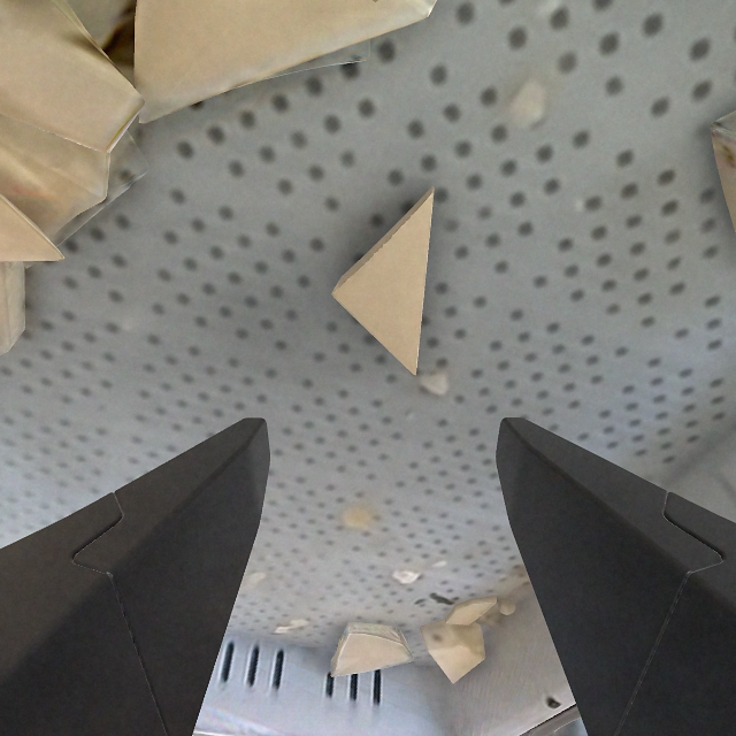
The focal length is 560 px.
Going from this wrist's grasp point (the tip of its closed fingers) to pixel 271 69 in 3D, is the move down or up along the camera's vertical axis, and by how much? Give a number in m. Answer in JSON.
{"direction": "up", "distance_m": 0.069}

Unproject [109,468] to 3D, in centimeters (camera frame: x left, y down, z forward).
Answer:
(10.7, 4.2, 23.2)

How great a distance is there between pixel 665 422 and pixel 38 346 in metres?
0.23

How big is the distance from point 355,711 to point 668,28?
35.4 centimetres

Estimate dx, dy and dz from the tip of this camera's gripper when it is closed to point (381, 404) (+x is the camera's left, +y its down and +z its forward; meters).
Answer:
(-0.002, 0.001, 0.099)

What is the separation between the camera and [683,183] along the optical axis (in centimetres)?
14.9

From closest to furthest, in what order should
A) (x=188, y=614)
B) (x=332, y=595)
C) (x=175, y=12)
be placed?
(x=188, y=614)
(x=175, y=12)
(x=332, y=595)

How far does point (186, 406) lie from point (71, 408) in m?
0.04

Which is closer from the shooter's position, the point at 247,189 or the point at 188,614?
the point at 188,614

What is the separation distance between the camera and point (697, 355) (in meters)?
0.19

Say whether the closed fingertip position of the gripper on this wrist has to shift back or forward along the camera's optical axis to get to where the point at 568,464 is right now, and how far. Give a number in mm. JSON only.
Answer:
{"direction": "back", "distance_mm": 27}

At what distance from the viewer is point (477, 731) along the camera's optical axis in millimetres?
316

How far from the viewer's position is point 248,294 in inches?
6.85

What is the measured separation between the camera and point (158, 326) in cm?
18.2

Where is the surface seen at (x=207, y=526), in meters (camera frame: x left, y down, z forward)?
(0.021, 0.021, 0.074)

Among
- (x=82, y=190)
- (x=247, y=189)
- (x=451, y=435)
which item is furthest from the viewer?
(x=451, y=435)

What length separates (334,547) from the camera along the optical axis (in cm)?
27.0

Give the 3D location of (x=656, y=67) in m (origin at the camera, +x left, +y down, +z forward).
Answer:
(-0.067, -0.070, 0.131)

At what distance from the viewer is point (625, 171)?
0.15m

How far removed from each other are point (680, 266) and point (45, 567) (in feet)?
0.57

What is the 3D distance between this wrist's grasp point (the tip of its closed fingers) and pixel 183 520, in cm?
4.7

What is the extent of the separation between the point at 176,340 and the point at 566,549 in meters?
0.15

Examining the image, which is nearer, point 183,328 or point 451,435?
point 183,328

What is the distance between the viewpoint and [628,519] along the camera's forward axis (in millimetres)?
62

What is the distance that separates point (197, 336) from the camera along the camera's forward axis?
18.5 centimetres

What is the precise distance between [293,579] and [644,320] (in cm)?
21.0
